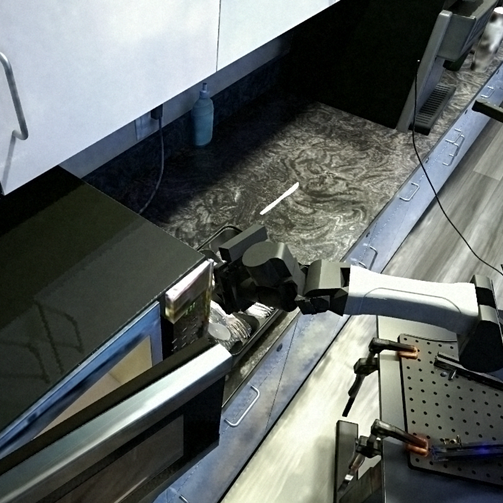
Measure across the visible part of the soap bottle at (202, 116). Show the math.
Real span ≈ 18.0 cm
Edges: (202, 88), (202, 146)
Span in the image = 146 - 88 = 58 px
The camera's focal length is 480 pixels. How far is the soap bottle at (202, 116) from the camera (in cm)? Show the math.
Depth = focal length · real span / span in the image = 480 · 18.0 / 58 = 149.0 cm
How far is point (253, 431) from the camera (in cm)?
141.0
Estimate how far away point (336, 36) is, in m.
1.582
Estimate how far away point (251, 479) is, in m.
1.590
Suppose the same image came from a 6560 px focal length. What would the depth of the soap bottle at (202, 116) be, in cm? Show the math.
Depth = focal length · real span / span in the image = 6560 · 18.0 / 58 = 2035.9 cm
